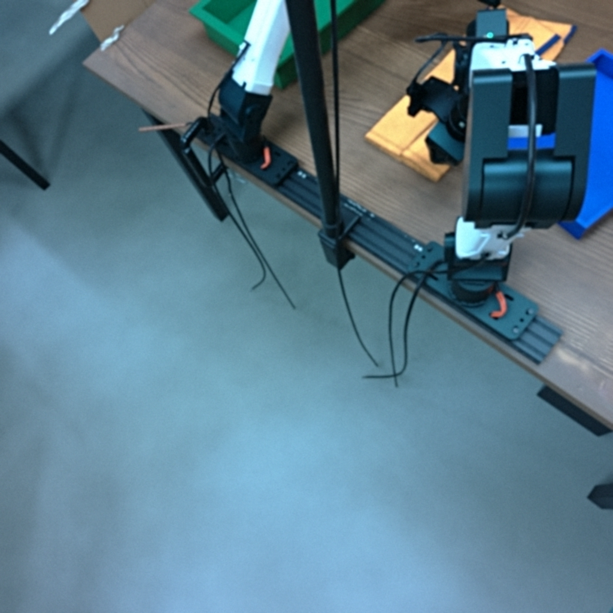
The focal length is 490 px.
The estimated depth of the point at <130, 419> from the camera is 1.63 meters.
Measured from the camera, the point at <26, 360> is 1.80 meters away.
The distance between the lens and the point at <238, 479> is 1.49 meters.
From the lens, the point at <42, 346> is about 1.81 meters away.
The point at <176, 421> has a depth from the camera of 1.60 meters.
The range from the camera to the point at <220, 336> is 1.68 meters.
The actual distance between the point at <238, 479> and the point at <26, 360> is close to 0.93 meters.
